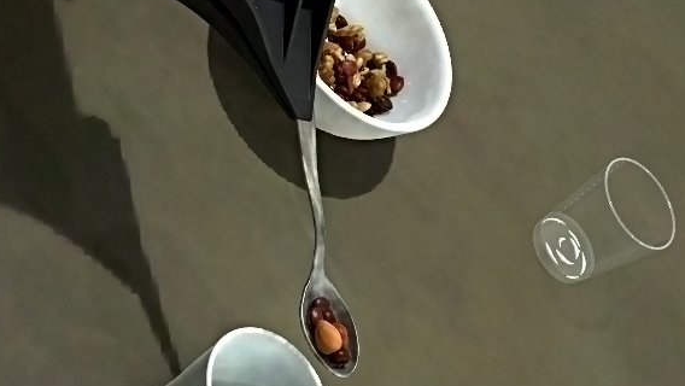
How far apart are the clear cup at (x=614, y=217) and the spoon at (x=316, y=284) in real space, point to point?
Approx. 0.36 m
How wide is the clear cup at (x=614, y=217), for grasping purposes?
Approx. 0.07 m
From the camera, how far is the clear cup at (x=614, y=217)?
Approx. 1.36 m
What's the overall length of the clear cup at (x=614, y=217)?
Approx. 0.11 m
